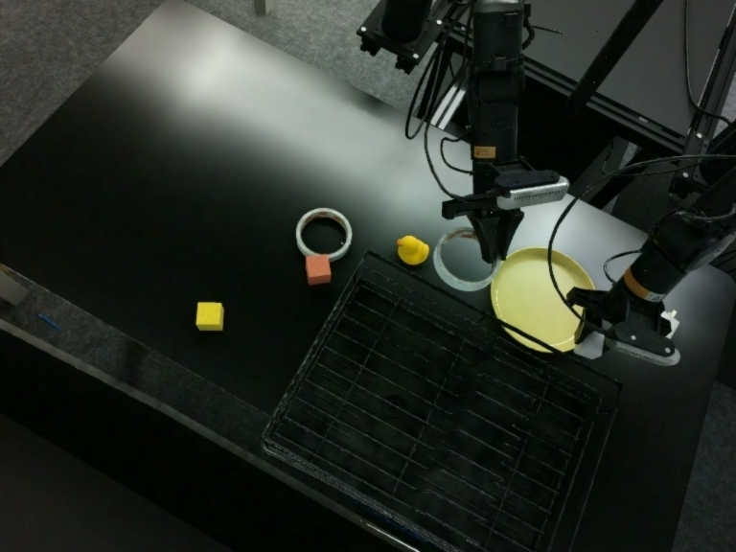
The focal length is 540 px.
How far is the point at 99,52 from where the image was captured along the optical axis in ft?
5.890

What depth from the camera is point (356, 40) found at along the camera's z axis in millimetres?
1941

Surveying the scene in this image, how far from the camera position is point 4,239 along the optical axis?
2.771ft

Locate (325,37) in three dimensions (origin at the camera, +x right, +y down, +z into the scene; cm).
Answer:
(-15.2, -84.9, 192.9)

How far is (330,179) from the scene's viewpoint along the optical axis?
0.951m

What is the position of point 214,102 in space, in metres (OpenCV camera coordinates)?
(-0.279, -0.316, 0.982)

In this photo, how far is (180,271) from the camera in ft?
2.816

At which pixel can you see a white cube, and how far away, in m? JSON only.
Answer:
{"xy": [590, 347], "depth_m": 0.802}

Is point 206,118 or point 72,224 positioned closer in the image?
point 72,224

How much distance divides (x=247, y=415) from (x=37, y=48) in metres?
1.394

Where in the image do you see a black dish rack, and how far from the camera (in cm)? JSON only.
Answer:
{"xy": [361, 408], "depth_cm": 80.3}

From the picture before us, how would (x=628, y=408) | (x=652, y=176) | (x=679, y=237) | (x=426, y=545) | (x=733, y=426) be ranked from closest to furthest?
(x=679, y=237) → (x=628, y=408) → (x=426, y=545) → (x=733, y=426) → (x=652, y=176)

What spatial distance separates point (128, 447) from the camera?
53.93 inches

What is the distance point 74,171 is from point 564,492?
0.930 m

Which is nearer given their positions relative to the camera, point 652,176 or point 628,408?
point 628,408

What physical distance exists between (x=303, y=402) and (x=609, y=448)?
1.559 ft

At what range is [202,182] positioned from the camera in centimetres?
92.0

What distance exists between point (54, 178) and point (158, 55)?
30.3 cm

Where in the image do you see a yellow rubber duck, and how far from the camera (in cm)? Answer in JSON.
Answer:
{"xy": [416, 256], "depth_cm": 89.3}

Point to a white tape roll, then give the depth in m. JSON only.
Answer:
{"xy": [334, 217], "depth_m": 0.912}

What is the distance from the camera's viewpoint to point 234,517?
1339 millimetres

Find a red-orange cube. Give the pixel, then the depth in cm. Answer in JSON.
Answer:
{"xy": [312, 265], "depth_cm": 84.9}

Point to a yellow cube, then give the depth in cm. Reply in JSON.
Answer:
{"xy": [214, 310], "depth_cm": 80.7}
